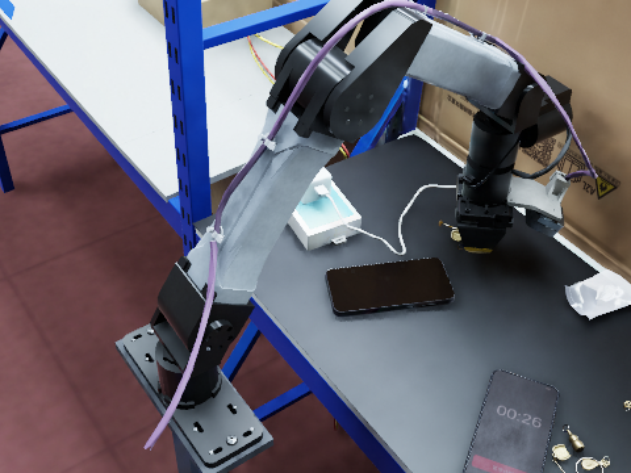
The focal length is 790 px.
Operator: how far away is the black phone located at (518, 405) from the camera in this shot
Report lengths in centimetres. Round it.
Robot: 86 cm.
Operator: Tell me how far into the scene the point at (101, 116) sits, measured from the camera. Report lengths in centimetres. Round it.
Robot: 127 cm.
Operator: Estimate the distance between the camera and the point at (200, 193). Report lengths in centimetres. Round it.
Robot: 106 cm.
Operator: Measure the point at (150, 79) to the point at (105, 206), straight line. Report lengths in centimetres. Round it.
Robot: 95 cm.
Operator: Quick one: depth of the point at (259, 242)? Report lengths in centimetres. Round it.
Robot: 76 cm.
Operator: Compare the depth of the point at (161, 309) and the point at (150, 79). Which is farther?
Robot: The point at (150, 79).
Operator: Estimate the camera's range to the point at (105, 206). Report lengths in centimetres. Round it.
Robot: 223 cm.
